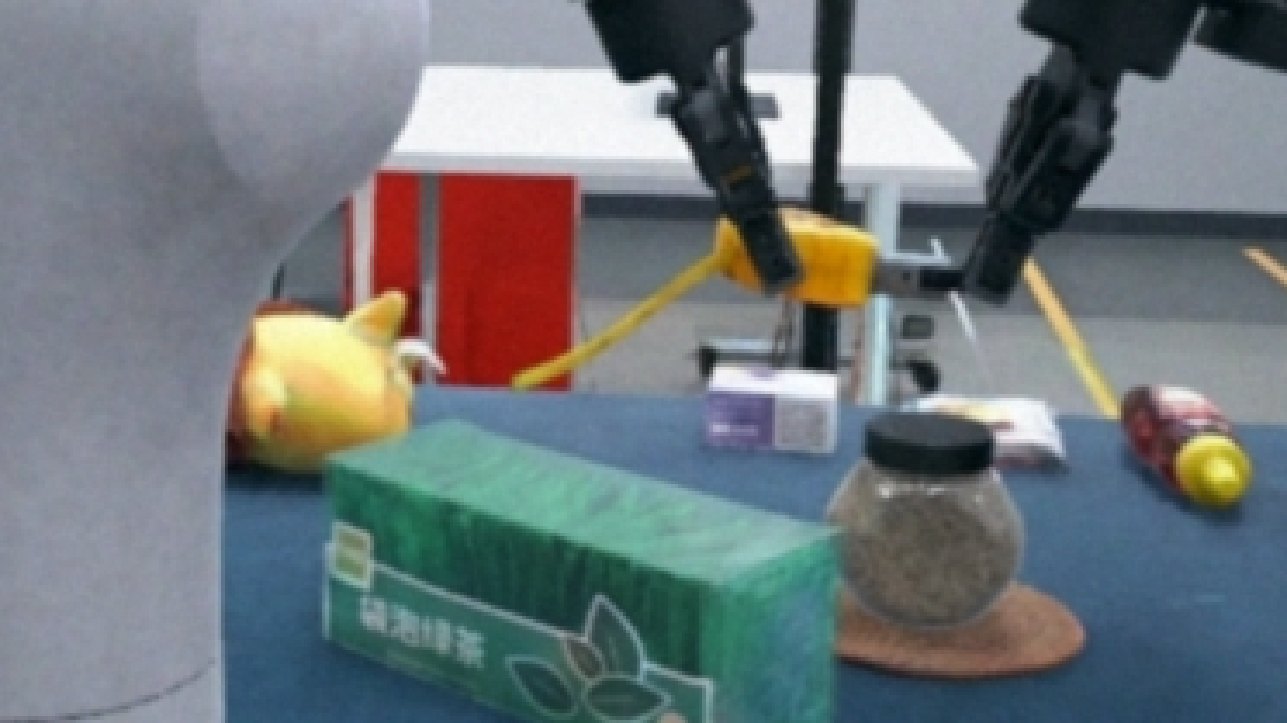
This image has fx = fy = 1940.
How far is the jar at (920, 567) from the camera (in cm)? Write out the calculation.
Real size: about 7.5 cm
Opposite edges: (916, 625), (928, 477)
Apparent size = sqrt((928 - 916)^2 + (625 - 477)^2) = 148 px
Distance = focal length * real size / apparent size = 1940 * 7.5 / 148 = 98.3 cm
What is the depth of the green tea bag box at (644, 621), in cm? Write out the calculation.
Real size: about 25.5 cm
Opposite edges: (325, 532), (836, 676)
Apparent size = sqrt((836 - 325)^2 + (676 - 532)^2) = 531 px
Distance = focal length * real size / apparent size = 1940 * 25.5 / 531 = 93.2 cm
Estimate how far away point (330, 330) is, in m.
1.244
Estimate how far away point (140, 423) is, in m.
0.532
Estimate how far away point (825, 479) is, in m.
1.239
